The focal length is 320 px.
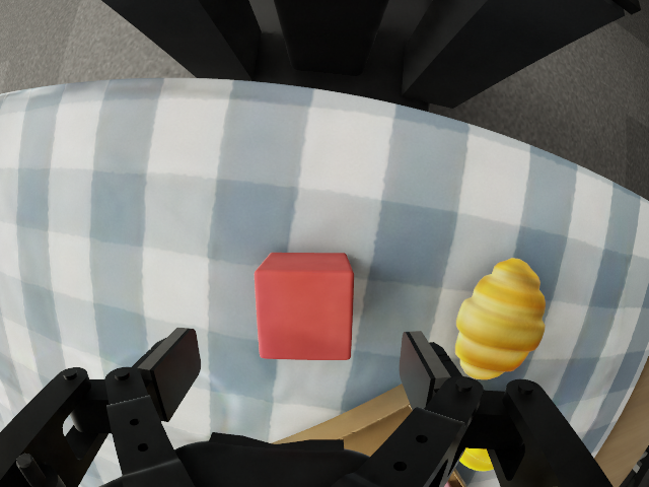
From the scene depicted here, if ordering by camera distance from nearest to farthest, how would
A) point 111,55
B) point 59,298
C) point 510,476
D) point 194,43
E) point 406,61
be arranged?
point 510,476
point 59,298
point 194,43
point 406,61
point 111,55

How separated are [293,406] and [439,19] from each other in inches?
22.84

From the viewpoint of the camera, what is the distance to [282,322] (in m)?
0.16

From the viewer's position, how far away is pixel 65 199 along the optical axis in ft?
0.64

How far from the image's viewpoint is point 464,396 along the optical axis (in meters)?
0.07

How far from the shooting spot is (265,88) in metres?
0.18

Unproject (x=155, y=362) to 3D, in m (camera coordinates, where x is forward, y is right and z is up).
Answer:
(0.089, -0.056, -0.039)

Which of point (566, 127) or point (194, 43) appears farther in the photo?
point (566, 127)

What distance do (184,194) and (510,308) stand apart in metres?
0.22

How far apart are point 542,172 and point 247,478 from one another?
24.9 cm

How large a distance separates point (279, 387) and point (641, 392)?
0.47 metres

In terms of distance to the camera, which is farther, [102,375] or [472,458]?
[102,375]

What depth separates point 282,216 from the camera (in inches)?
7.82

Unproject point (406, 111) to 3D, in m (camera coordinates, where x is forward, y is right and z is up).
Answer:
(0.187, 0.053, 0.085)

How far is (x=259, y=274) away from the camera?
15.3cm

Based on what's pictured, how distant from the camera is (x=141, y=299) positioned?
0.21m

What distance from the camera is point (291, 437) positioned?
0.23m
